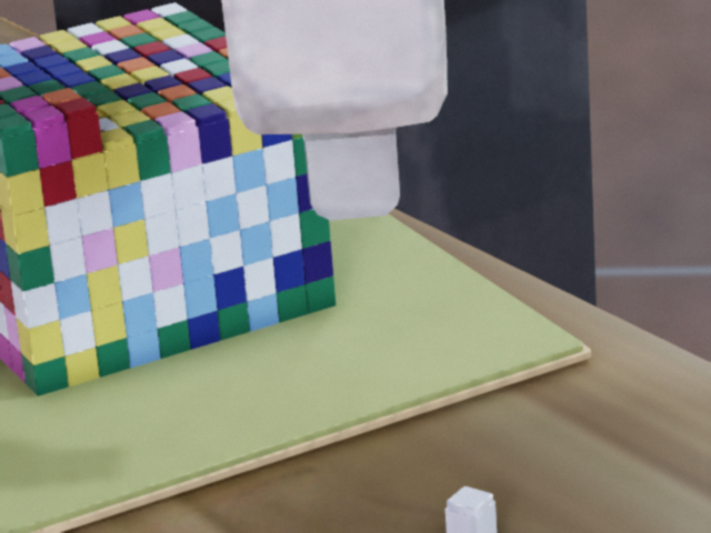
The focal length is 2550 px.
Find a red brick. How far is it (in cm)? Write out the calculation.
Location: (81, 120)
Endpoints: (73, 100), (90, 154)
Span in the image = sqrt((90 - 73)^2 + (154 - 100)^2) = 57 px
Actual span ≈ 1.3 cm
Distance = focal length * actual span / span in the image = 2550 * 1.3 / 57 = 58.2 cm
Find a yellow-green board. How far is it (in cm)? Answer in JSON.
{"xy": [361, 368], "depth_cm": 60.2}
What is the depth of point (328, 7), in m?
0.410
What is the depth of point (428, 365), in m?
0.601
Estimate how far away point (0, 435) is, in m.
0.584
